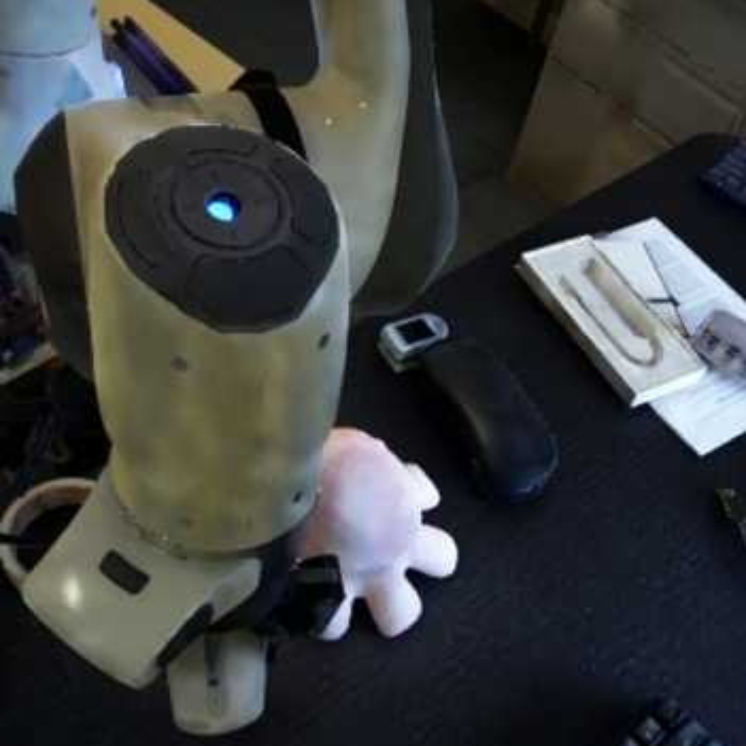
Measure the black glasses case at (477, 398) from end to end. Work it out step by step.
Physical span ≈ 16.8 cm
Edges: (439, 338), (536, 492)
Span in the image = √((536 − 439)² + (492 − 338)²) = 182 px
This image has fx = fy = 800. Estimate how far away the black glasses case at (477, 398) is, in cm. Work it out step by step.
Distance = focal length × physical span / span in the image = 800 × 16.8 / 182 = 73.8 cm
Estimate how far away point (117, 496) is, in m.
0.317
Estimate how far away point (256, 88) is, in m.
0.317
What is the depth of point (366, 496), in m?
0.557
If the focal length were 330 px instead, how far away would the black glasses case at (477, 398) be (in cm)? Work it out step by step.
Distance = focal length × physical span / span in the image = 330 × 16.8 / 182 = 30.5 cm
